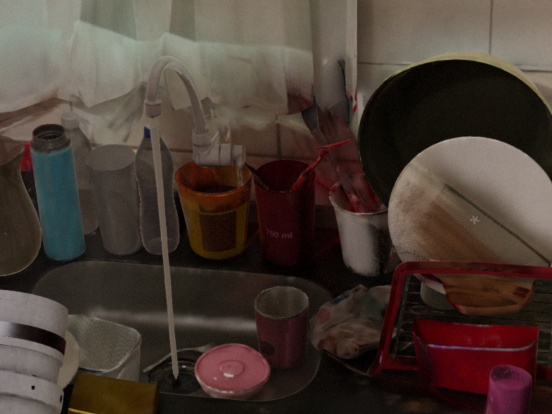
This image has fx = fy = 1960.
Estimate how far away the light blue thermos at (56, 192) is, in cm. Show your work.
Actual size: about 21.6 cm
Edges: (47, 123), (66, 259)
Size in the image = sqrt((66 - 47)^2 + (259 - 123)^2) = 137 px
Distance from the camera = focal length * actual size / size in the image = 1960 * 21.6 / 137 = 309.0 cm
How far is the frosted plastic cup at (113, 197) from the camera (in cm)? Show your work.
Actual size: about 17.3 cm
Edges: (109, 144), (118, 255)
Size in the image = sqrt((118 - 109)^2 + (255 - 144)^2) = 111 px
Distance from the camera = focal length * actual size / size in the image = 1960 * 17.3 / 111 = 305.5 cm
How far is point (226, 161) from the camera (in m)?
2.953
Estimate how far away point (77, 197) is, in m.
2.996
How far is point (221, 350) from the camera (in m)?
2.965
